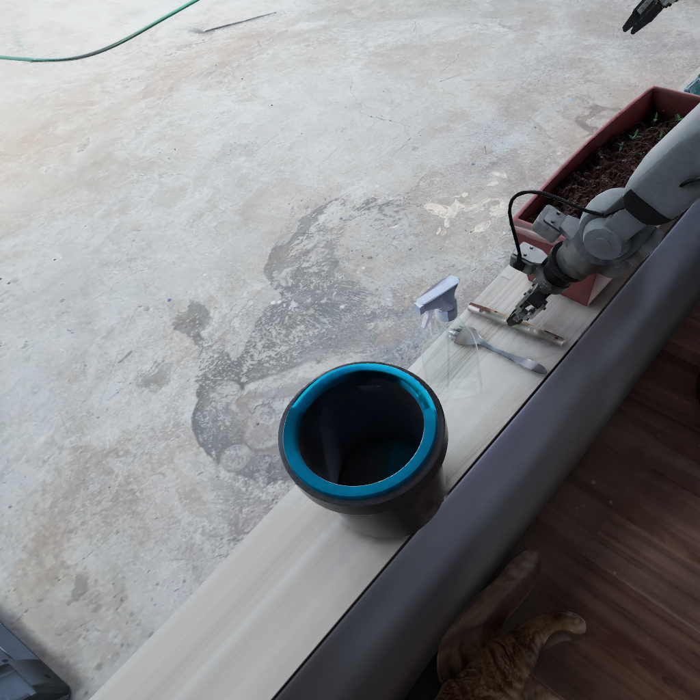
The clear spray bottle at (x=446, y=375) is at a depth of 1.06 m.
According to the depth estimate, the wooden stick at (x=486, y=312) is 1.21 m from the camera.
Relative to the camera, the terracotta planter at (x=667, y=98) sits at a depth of 1.30 m.
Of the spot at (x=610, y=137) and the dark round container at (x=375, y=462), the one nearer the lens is the dark round container at (x=375, y=462).
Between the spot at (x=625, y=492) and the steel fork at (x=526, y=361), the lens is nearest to the steel fork at (x=526, y=361).
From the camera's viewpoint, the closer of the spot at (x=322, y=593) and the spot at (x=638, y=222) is the spot at (x=638, y=222).
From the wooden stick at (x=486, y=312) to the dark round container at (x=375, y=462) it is 0.37 m.
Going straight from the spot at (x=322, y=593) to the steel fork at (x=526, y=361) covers 0.53 m.
